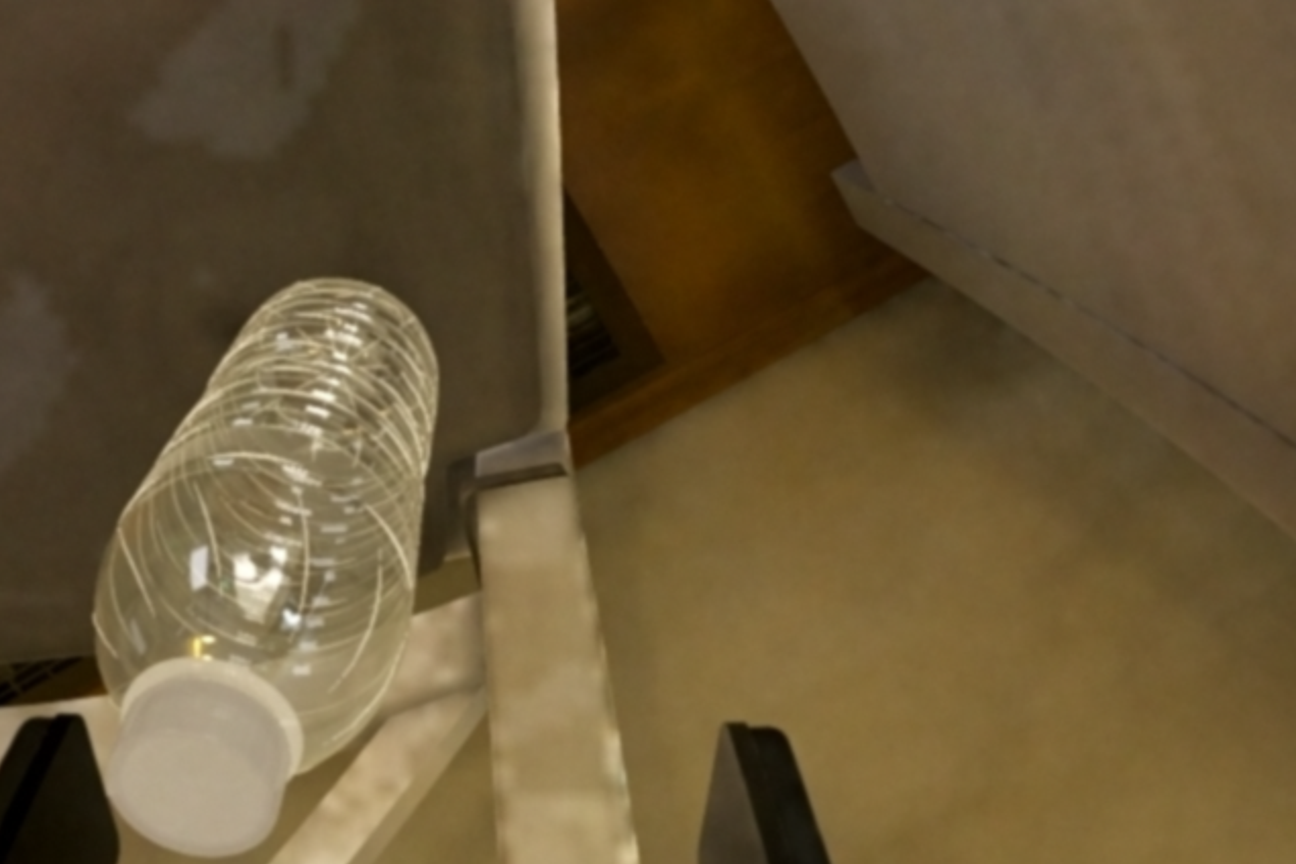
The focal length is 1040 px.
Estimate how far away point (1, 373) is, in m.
0.324
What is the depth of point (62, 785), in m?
0.096
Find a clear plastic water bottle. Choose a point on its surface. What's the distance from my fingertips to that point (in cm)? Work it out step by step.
Where the fingertips would meet: at (399, 756), depth ≈ 11.3 cm
Clear plastic water bottle: at (306, 443), depth ≈ 20.3 cm
Forward = object depth - fingertip depth = 20.3 - 11.3 = 9.0 cm
Right of the fingertips ≈ -2.6 cm
Down from the fingertips ≈ -3.7 cm
Distance = sqrt(forward^2 + right^2 + down^2) = sqrt(9.0^2 + (-2.6)^2 + (-3.7)^2) = 10.1 cm
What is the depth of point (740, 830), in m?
0.093
